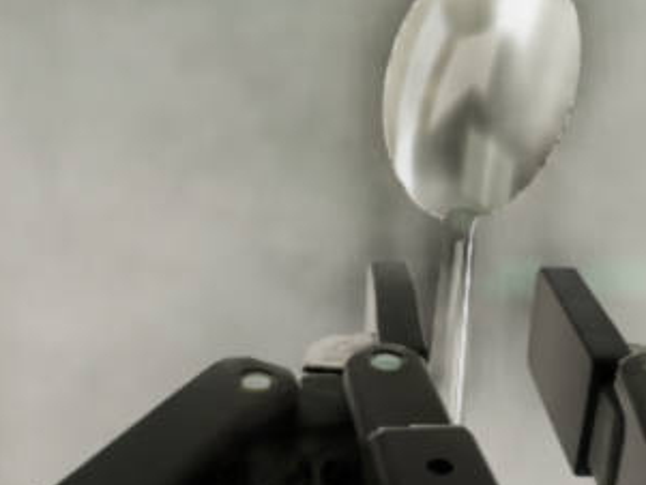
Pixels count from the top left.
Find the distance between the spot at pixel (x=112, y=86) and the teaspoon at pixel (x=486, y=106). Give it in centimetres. about 6.9 centimetres
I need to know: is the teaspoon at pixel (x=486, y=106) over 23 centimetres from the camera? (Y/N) N
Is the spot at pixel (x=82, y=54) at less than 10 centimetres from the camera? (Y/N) N
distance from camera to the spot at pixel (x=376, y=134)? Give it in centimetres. about 16.4 centimetres
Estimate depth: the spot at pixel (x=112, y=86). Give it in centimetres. about 16.1 centimetres
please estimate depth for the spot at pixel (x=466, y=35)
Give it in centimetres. about 15.2 centimetres
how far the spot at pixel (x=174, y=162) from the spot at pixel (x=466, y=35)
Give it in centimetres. about 5.9 centimetres
